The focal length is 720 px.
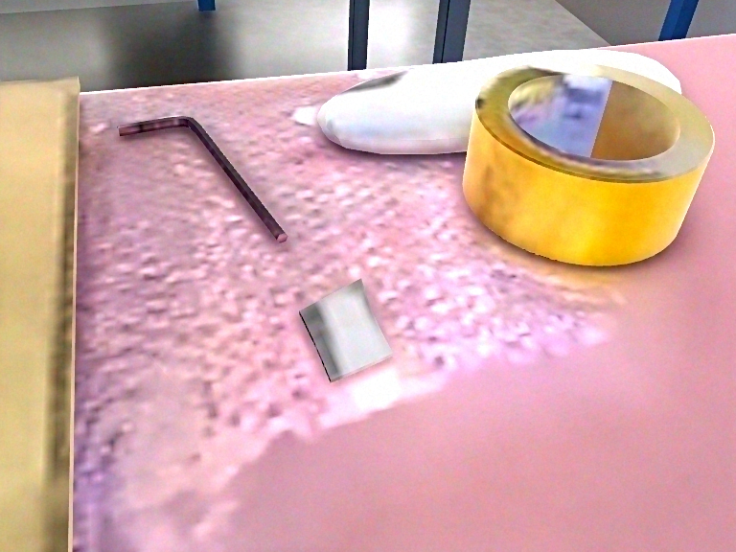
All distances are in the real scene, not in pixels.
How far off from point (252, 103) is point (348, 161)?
0.078m

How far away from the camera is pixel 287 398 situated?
0.830 ft

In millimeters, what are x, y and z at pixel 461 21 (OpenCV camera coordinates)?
(159, -432, 1213)

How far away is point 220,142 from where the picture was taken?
0.375 metres

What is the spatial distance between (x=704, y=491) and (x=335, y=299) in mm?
148

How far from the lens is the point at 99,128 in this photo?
1.239 feet

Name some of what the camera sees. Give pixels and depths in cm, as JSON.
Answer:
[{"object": "yellow tape roll", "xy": [628, 180], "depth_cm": 28.6}, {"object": "small grey rectangle", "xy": [338, 348], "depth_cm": 26.9}]

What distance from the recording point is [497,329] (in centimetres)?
28.5

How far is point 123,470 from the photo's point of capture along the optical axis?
228 millimetres

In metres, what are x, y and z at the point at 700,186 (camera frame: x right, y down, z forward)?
(0.171, -0.046, 0.368)

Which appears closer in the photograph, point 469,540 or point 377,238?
point 469,540

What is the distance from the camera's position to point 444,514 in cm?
22.3

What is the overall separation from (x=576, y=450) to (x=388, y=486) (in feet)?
0.218

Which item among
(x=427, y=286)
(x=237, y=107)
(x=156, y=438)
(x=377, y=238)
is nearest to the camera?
(x=156, y=438)

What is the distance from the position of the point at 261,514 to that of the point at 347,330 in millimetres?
81

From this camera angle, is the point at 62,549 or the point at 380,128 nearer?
the point at 62,549

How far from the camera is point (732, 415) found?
25.9cm

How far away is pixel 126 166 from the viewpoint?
0.353 metres
